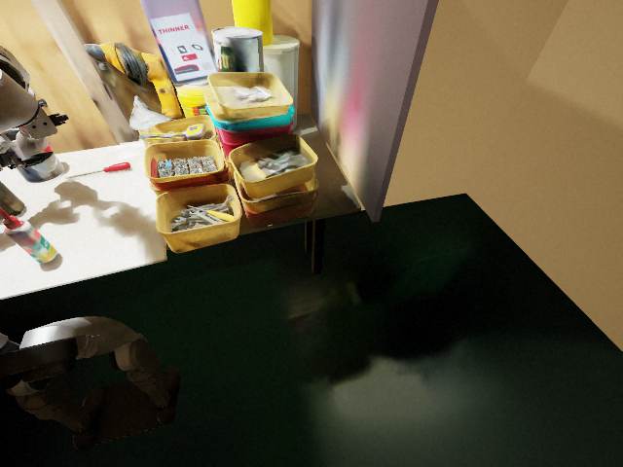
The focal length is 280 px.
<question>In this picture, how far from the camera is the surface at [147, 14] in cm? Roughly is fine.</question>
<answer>It's roughly 81 centimetres from the lens.</answer>
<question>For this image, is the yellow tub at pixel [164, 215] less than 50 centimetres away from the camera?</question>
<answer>nope</answer>
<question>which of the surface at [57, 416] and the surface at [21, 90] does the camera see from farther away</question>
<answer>Looks like the surface at [57, 416].</answer>
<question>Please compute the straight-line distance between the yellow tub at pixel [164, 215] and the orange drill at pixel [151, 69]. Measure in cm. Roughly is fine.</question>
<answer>Approximately 52 centimetres.</answer>
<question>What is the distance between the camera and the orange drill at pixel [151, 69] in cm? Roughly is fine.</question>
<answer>I'd estimate 92 centimetres.</answer>
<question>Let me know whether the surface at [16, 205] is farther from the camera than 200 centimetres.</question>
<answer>nope</answer>
